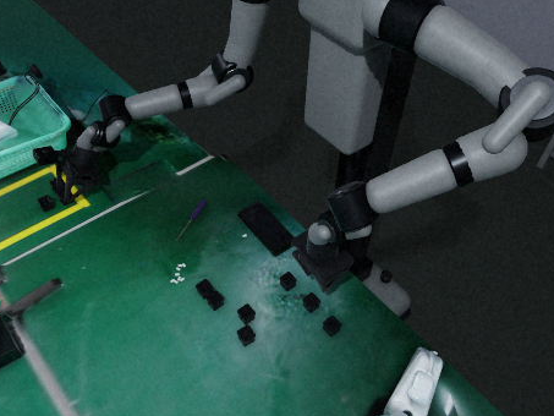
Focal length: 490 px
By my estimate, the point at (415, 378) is 89.7cm from the camera.
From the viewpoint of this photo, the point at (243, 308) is 101.1cm away.
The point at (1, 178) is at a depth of 126.9cm.
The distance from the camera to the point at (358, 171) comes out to 129.8cm.
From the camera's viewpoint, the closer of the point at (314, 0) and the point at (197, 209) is the point at (314, 0).
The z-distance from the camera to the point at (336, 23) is 89.8cm.
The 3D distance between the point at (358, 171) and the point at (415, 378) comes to 57.4cm.
